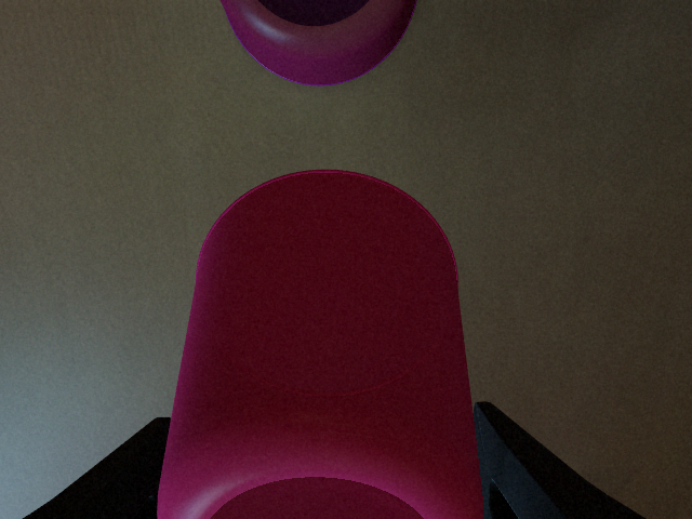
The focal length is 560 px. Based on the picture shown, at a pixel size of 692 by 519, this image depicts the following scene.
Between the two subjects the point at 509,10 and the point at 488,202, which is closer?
the point at 509,10

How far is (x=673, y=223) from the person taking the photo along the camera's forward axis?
10.01 inches

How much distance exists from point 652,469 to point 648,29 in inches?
8.70

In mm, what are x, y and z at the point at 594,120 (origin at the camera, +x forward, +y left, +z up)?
(237, -104, 58)

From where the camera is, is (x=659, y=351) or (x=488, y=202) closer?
(x=488, y=202)

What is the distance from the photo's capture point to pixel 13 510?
0.303 m

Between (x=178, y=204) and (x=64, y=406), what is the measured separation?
12.7 cm

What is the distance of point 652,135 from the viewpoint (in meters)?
0.240

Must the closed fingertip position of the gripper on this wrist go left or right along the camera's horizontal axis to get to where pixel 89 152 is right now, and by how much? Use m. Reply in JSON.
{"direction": "left", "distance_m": 0.106}

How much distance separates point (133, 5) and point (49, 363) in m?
0.174

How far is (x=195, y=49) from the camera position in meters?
0.223

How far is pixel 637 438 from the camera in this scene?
0.295 meters

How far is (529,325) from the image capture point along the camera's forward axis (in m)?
0.270

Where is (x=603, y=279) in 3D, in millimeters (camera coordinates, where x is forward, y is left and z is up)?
(263, -119, -9)

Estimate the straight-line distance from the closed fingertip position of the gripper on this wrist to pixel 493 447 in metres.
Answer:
0.035

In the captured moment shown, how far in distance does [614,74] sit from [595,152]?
32 millimetres

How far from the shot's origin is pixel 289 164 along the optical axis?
9.45 inches

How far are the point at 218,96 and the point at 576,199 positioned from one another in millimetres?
161

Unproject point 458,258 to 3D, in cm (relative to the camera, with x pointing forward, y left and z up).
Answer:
(25.7, -5.2, 0.0)

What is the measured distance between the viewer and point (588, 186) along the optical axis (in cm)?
24.7

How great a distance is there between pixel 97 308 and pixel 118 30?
126 mm

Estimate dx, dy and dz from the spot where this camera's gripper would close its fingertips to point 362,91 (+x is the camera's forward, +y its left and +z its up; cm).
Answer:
(11.7, -1.2, 10.5)

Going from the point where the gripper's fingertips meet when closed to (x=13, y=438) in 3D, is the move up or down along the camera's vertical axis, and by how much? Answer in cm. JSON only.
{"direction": "down", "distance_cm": 5.9}

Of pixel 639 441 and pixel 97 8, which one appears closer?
pixel 97 8

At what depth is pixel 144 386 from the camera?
0.908 ft

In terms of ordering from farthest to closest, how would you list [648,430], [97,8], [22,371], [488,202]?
1. [648,430]
2. [22,371]
3. [488,202]
4. [97,8]

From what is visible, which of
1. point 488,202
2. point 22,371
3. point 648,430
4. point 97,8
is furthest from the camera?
point 648,430
